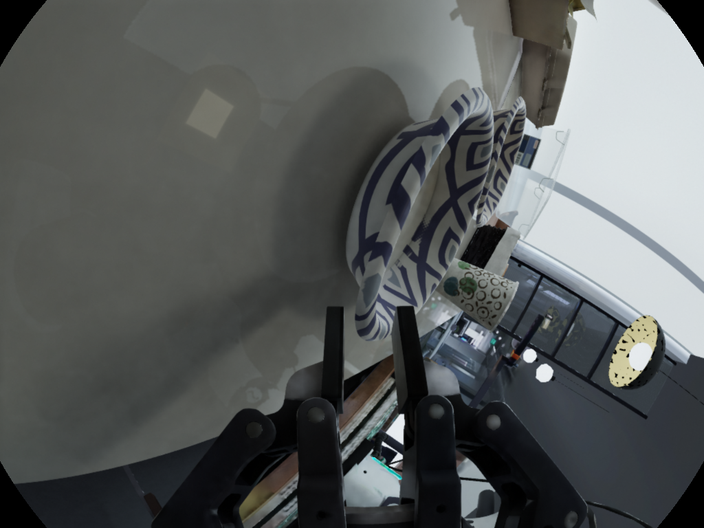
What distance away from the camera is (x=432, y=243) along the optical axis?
0.206m

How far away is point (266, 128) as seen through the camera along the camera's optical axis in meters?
0.073

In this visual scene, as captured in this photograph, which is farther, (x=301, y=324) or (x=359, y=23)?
(x=301, y=324)

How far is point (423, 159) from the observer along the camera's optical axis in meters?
0.083

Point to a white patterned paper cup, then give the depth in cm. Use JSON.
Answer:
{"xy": [467, 286], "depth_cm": 37.5}

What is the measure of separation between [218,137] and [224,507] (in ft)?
0.379

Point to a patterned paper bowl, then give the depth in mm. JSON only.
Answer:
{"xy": [386, 225], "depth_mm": 87}

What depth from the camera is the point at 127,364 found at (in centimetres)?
6.6

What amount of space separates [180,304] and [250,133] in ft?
0.188

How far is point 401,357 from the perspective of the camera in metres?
0.094

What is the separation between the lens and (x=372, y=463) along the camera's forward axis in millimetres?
416

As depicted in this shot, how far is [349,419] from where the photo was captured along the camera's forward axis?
41.5 cm

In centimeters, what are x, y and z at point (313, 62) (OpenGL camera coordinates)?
(-1.2, 6.4, -7.2)

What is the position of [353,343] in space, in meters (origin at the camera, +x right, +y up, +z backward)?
(0.001, -0.068, -0.232)

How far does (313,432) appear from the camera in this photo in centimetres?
6.9

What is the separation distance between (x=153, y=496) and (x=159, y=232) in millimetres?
600

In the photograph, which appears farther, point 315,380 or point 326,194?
point 326,194

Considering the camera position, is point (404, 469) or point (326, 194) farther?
point (326, 194)

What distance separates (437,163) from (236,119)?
151mm
